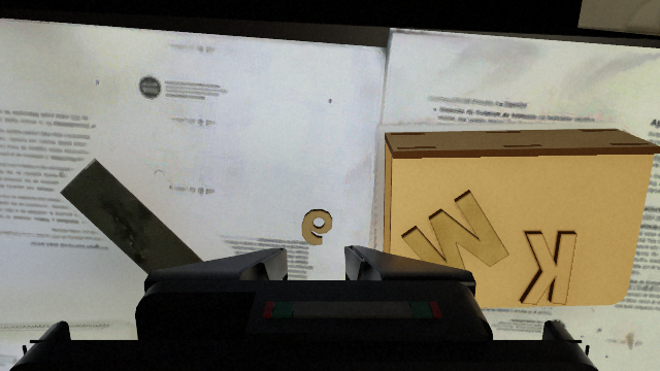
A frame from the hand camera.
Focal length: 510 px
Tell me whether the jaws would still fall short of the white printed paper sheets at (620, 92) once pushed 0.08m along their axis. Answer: Nope.
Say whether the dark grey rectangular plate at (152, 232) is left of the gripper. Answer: Yep.
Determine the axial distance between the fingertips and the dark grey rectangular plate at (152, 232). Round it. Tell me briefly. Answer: Still 0.04m.
